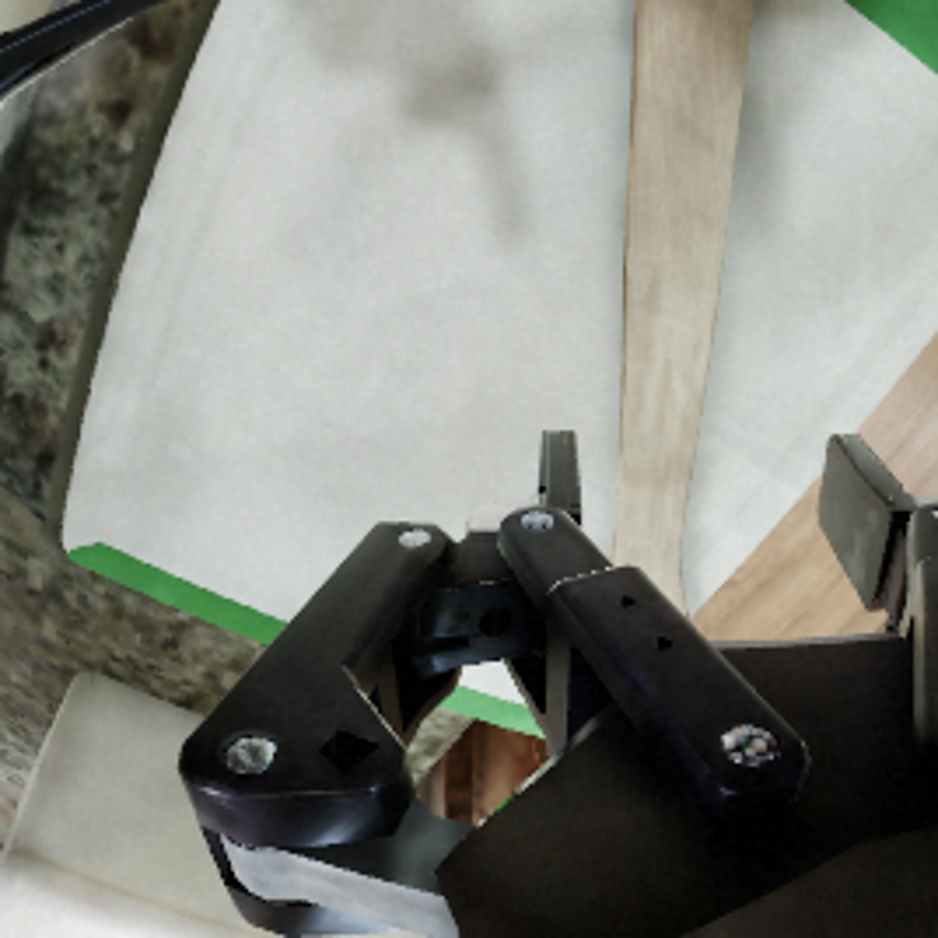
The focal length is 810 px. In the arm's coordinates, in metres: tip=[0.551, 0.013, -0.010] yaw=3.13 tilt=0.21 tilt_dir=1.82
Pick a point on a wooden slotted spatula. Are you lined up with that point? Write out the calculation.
Wooden slotted spatula: pixel (673, 176)
Where the gripper would land: (667, 379)
Gap right in the picture: about -0.004 m
Gap up in the picture: about 0.053 m
Picture right, in the arm's axes = (cos(yaw), sin(yaw)) = (cos(3.13), sin(3.13)) = (-1.000, 0.012)
Picture up, in the arm's axes = (-sin(yaw), cos(yaw)) = (-0.012, -1.000)
Move = gap right * picture right + gap up * picture up = -0.004 * (-1.000, 0.012) + 0.053 * (-0.012, -1.000) = (0.003, -0.053) m
Target = tip + move = (0.551, 0.013) + (0.003, -0.053) = (0.554, -0.040) m
Length of the move = sqrt(0.003^2 + (-0.053)^2) = 0.053 m
Lined up (within 0.02 m)? 0.053 >= 0.02, so no
